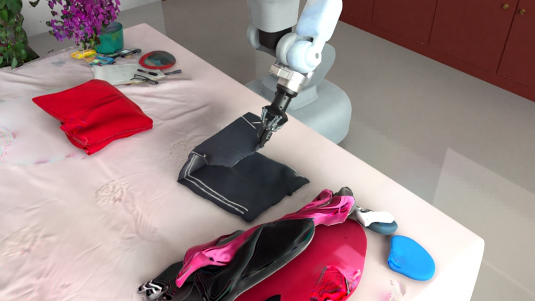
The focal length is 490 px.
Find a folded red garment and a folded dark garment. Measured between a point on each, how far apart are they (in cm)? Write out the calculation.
Folded red garment: pixel (101, 120), depth ~ 175.5 cm
Folded dark garment: pixel (251, 176), depth ~ 160.8 cm
Offset in the image plane ~ 57.8 cm
Depth offset = 175.5 - 160.8 = 14.7 cm
Total distance = sqrt(offset in the image plane**2 + depth offset**2) = sqrt(57.8**2 + 14.7**2) = 59.6 cm
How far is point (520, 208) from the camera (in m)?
2.19
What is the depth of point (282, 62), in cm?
217.5
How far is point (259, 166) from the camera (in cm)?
164.7
